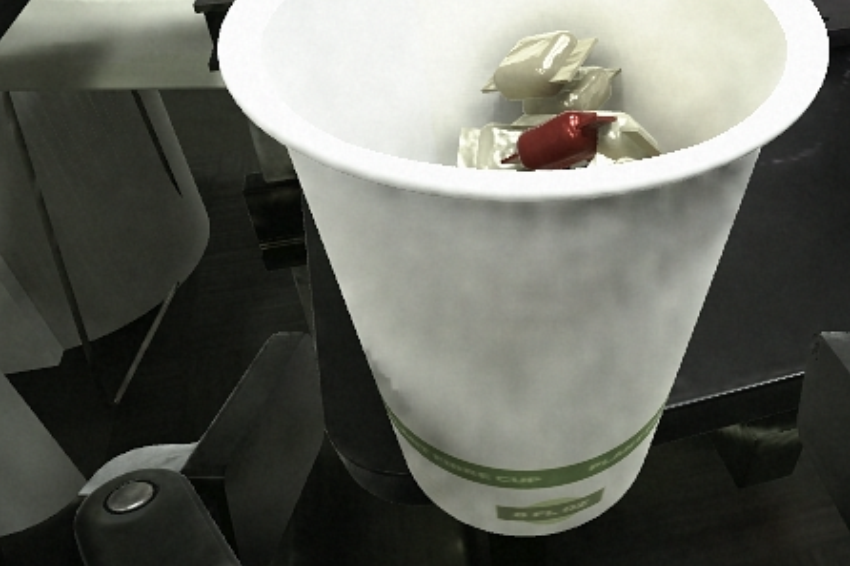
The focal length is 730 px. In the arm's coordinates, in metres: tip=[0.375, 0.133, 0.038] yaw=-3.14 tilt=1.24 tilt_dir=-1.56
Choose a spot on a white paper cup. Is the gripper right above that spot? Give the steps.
White paper cup: at (445, 117)
Spot straight below the gripper: (559, 367)
Offset right in the picture ≈ -0.025 m
Offset up in the picture ≈ 0.049 m
Picture right, in the arm's axes = (cos(yaw), sin(yaw)) = (cos(-3.14), sin(-3.14)) = (-1.000, -0.002)
Picture up, in the arm's axes = (-sin(yaw), cos(yaw)) = (0.002, -1.000)
Move = offset right · picture right + offset up · picture up = -0.025 · (-1.000, -0.002) + 0.049 · (0.002, -1.000) = (0.025, -0.049) m
New position = tip + move = (0.375, 0.133) + (0.025, -0.049) = (0.400, 0.084) m
Length of the move = √(0.025² + (-0.049)²) = 0.055 m
Lined up (within 0.02 m)? 0.055 ≥ 0.02, so no
